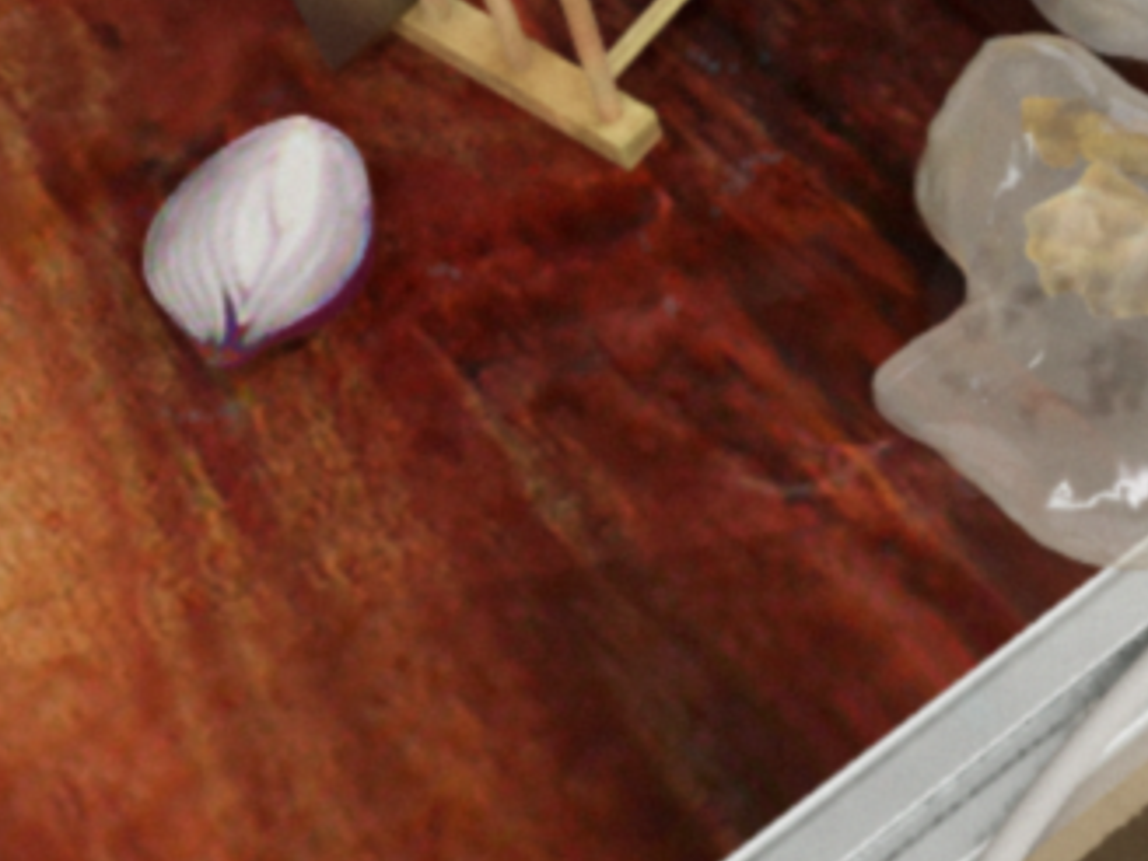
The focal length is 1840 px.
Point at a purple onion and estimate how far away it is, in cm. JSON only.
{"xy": [260, 225], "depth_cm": 64.3}
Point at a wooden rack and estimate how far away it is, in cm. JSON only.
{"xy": [603, 110], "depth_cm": 67.0}
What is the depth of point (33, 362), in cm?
67.3
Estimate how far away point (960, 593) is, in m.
0.590
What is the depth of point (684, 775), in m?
0.570
